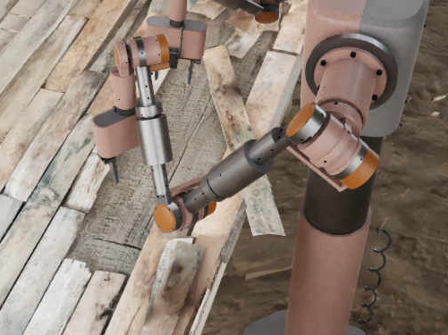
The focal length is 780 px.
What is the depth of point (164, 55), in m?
1.45
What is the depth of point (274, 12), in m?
2.01
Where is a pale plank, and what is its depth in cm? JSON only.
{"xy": [261, 92], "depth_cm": 215.0}
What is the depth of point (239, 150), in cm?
138.6
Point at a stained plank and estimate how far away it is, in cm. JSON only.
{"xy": [227, 91], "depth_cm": 213.5}
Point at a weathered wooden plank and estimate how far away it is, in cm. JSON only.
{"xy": [23, 180], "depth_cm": 195.1}
